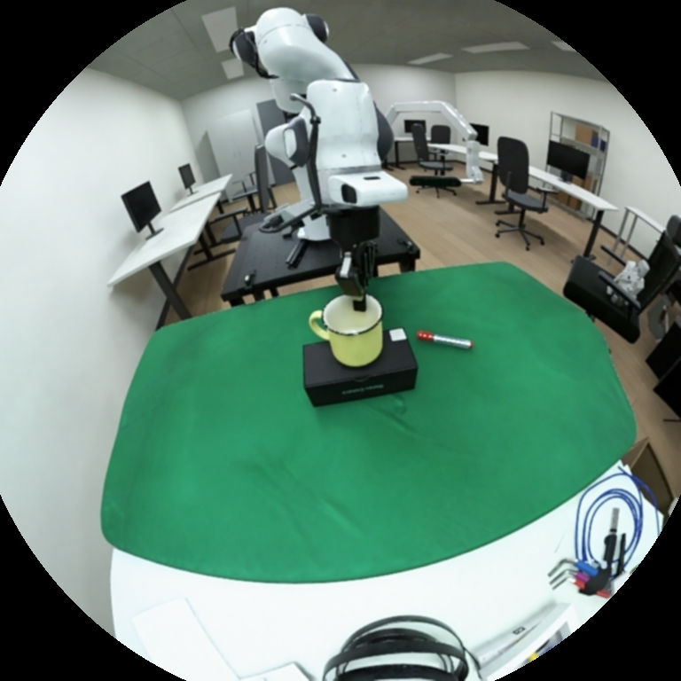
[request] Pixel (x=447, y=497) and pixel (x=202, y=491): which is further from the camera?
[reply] Pixel (x=202, y=491).
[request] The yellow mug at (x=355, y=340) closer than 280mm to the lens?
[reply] No.
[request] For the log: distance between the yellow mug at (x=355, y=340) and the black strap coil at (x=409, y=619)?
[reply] ~445mm.
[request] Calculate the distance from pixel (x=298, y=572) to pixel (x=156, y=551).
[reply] ~299mm.
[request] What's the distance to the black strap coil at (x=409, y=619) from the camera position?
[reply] ~205mm.
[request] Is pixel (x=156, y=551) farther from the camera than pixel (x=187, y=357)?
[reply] No.
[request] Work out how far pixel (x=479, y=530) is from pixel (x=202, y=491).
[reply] ~492mm.
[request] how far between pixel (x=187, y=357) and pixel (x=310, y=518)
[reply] ~536mm.
